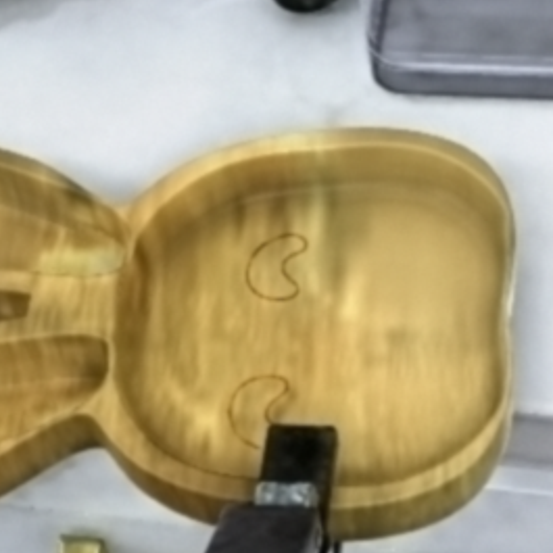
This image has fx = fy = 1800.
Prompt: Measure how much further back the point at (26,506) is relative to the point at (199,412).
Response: 14 centimetres

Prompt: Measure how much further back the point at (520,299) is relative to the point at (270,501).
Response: 10 centimetres

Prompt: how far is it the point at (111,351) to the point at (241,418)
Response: 5 centimetres

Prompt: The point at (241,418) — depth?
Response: 57 centimetres

